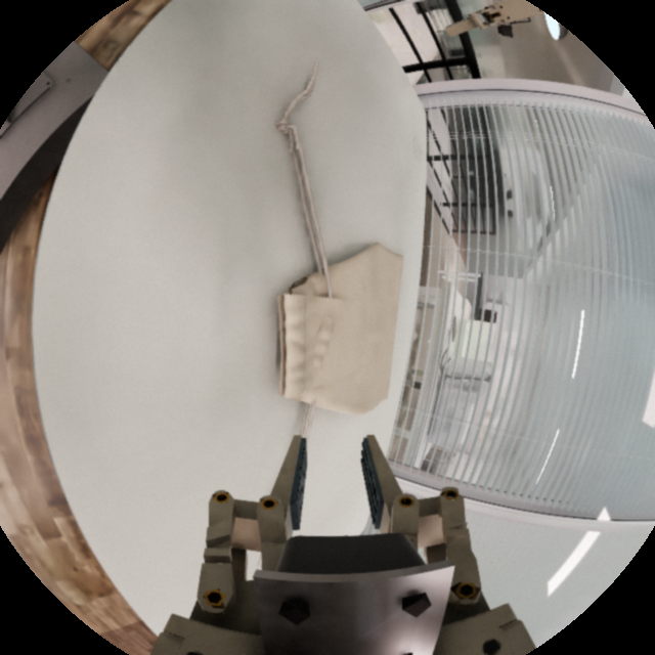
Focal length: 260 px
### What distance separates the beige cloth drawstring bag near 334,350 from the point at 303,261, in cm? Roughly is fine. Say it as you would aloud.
nine centimetres

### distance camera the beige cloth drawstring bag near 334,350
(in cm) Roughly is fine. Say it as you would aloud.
twenty-seven centimetres

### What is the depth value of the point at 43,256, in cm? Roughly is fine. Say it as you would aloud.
seven centimetres

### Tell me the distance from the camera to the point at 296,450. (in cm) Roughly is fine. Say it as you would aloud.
thirteen centimetres

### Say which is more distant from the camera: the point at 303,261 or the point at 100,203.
the point at 303,261

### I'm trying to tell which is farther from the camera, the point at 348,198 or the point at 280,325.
the point at 348,198

